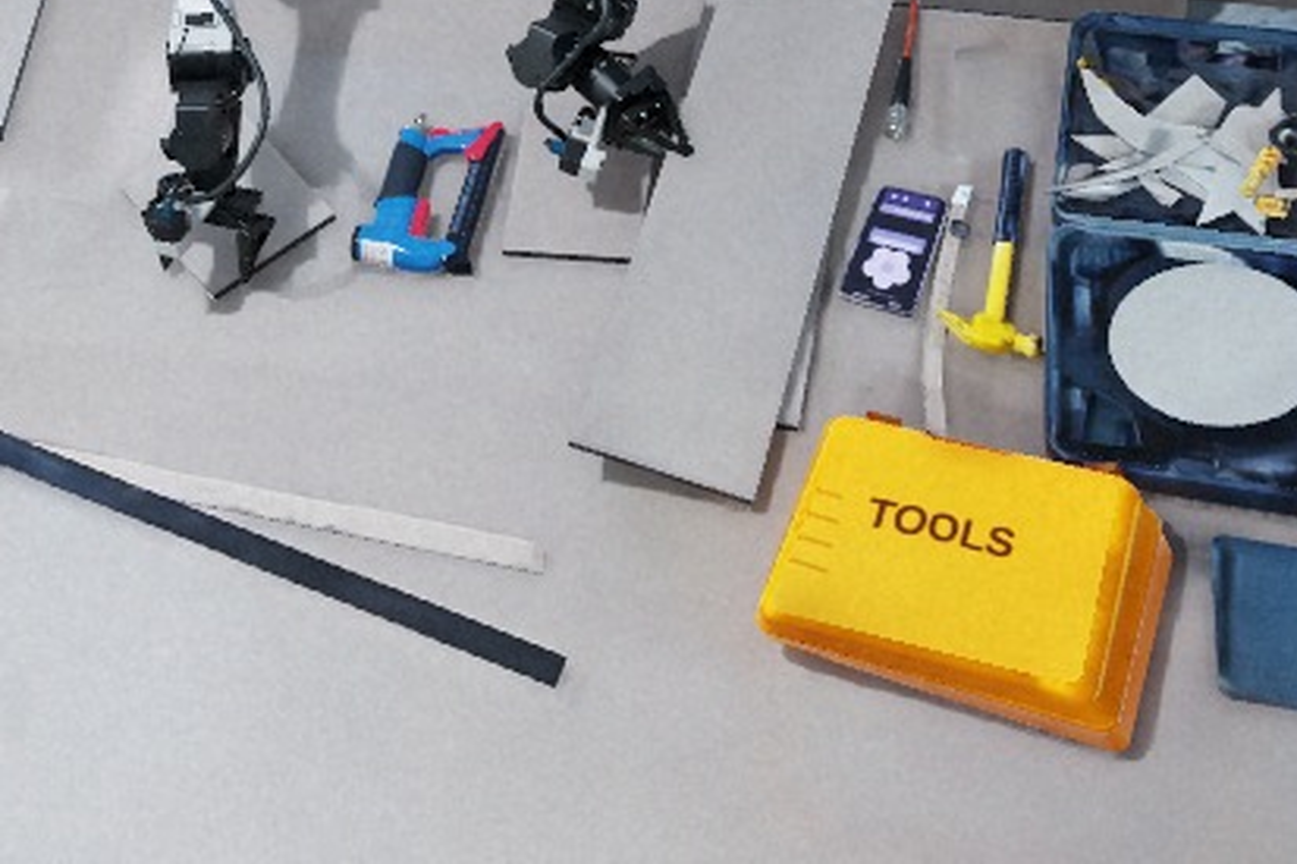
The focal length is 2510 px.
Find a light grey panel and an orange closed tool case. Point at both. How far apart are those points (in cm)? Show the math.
Light grey panel: pixel (711, 322), depth: about 271.2 cm
Orange closed tool case: pixel (887, 532), depth: about 250.9 cm
Gap across the image: about 27.6 cm
Depth gap = 271.2 - 250.9 = 20.3 cm
Distance = sqrt(gap across the image^2 + depth gap^2) = sqrt(27.6^2 + 20.3^2) = 34.3 cm
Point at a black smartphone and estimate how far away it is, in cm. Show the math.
Position in the image: (912, 240)
Edge pixels: (857, 237), (932, 262)
Size in the image = sqrt((932 - 857)^2 + (262 - 237)^2) = 79 px
Real size: about 8.9 cm
Depth = focal length * real size / size in the image = 2510 * 8.9 / 79 = 282.8 cm
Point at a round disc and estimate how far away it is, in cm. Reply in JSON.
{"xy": [1242, 318], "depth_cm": 270.5}
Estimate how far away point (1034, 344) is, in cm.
272.2
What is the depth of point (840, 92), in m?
2.89
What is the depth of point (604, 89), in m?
2.81
